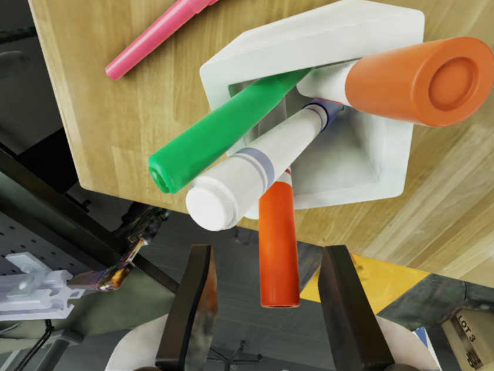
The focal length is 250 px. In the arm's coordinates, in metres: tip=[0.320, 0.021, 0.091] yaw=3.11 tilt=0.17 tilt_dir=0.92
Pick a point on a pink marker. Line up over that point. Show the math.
Pink marker: at (172, 17)
Spot straight below the gripper: (268, 237)
Gap right in the image ≈ -0.065 m
Gap up in the image ≈ 0.067 m
Image right, in the arm's axes = (cos(yaw), sin(yaw)) = (cos(3.11), sin(3.11)) = (-1.000, 0.032)
Image up, in the arm's axes = (-sin(yaw), cos(yaw)) = (-0.032, -1.000)
Move = gap right × image right + gap up × image up = -0.065 × (-1.000, 0.032) + 0.067 × (-0.032, -1.000) = (0.063, -0.069) m
Goal = tip + move = (0.320, 0.021) + (0.063, -0.069) = (0.383, -0.048) m
Length of the move = √(0.063² + (-0.069)²) = 0.093 m
Lined up to begin with (within 0.02 m)? 0.093 ≥ 0.02, so no
